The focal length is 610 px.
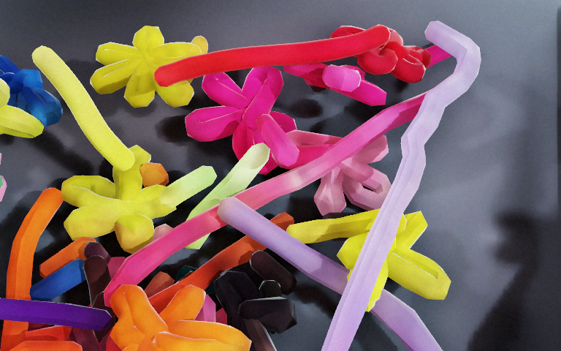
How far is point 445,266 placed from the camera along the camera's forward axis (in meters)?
0.18

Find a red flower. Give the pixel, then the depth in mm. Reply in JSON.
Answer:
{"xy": [397, 58], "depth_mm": 207}

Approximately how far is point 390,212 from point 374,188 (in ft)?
0.10

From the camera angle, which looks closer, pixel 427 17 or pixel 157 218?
pixel 157 218

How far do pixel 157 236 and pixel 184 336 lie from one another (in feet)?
0.15

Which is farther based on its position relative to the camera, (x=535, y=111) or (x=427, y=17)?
(x=427, y=17)

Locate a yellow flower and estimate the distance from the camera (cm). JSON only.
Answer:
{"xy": [111, 204], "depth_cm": 19.2}

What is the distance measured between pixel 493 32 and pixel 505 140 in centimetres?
5.2

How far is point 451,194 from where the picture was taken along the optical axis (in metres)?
0.20

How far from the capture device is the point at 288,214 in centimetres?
19.4

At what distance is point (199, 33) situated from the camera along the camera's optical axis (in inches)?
9.86

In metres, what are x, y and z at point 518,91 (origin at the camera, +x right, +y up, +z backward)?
(0.085, 0.030, -0.220)

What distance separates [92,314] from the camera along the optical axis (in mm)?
158

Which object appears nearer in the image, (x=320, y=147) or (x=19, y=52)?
(x=320, y=147)

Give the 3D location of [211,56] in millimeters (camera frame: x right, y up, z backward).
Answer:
(-21, 36, -185)

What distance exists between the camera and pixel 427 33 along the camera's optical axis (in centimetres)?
21.3

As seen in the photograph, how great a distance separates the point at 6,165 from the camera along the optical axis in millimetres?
221

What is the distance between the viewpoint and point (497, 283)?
181mm

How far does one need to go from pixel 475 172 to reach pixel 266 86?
76 millimetres
